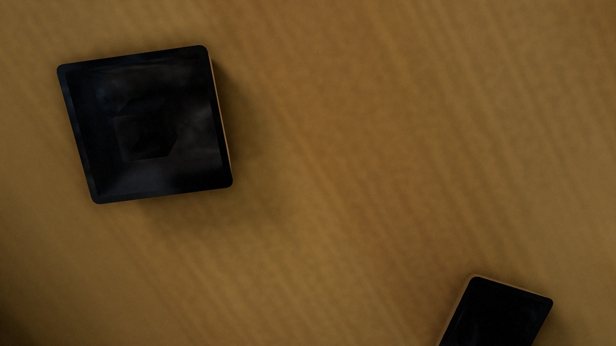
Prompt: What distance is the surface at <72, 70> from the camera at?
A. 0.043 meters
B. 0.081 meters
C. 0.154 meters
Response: B

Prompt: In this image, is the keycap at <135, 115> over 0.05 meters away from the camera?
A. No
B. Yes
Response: B

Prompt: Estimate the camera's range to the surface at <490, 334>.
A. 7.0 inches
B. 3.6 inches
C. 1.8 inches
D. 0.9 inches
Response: B

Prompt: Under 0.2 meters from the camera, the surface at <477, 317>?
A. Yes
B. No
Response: A

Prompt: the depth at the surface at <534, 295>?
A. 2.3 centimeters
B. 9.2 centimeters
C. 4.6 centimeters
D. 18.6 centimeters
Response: B

